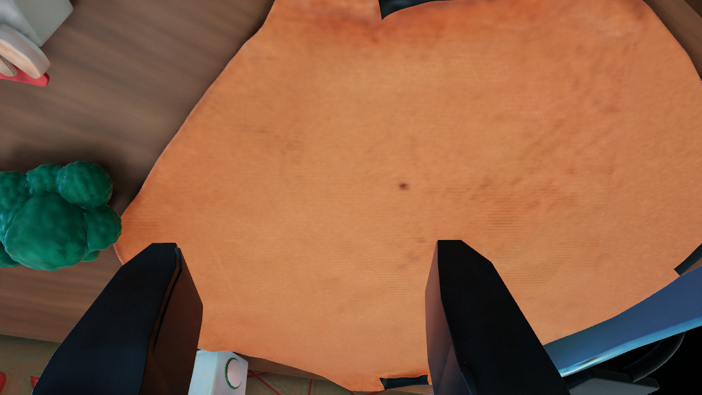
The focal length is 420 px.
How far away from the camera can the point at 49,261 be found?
0.149 meters

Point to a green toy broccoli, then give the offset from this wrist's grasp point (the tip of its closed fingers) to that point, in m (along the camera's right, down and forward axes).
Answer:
(74,199), offset (-0.093, -0.017, 0.052)

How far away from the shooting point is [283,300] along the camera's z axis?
24.5 centimetres

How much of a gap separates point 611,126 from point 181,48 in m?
0.161

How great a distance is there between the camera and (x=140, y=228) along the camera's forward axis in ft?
0.610

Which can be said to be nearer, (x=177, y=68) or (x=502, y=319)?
(x=502, y=319)

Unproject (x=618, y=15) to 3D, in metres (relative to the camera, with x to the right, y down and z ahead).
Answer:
(0.083, -0.057, 0.129)

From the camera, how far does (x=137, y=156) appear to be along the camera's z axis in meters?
0.162

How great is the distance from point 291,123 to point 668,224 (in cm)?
20.1

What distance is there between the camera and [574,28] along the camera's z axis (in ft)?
0.433

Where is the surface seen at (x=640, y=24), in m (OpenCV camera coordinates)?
(0.092, -0.055, 0.132)

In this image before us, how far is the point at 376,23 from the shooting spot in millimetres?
124

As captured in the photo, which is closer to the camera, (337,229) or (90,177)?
(90,177)

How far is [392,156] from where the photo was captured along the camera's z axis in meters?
0.168

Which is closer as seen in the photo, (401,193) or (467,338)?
(467,338)

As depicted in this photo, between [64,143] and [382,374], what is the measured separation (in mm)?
283

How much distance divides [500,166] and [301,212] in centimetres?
8.9

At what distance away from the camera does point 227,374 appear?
28.2 cm
